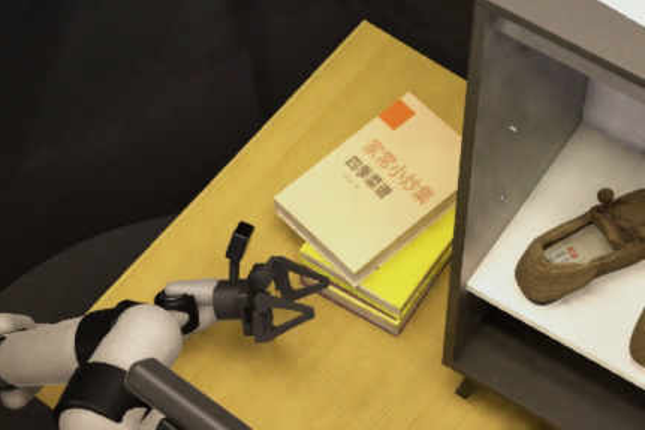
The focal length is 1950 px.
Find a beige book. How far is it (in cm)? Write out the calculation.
Location: (358, 235)
Edge pixels: (311, 245), (452, 130)
Size in pixels = √((452 - 311)² + (245 - 130)²) = 182 px
Physical size ≈ 27.1 cm
Depth = focal length · physical size / size in pixels = 1950 · 27.1 / 182 = 290.4 cm
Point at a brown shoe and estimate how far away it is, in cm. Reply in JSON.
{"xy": [561, 270], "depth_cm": 237.9}
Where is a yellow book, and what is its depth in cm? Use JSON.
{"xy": [395, 288], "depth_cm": 276.0}
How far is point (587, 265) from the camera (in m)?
2.383
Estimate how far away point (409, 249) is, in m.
2.791
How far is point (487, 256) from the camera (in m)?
2.486
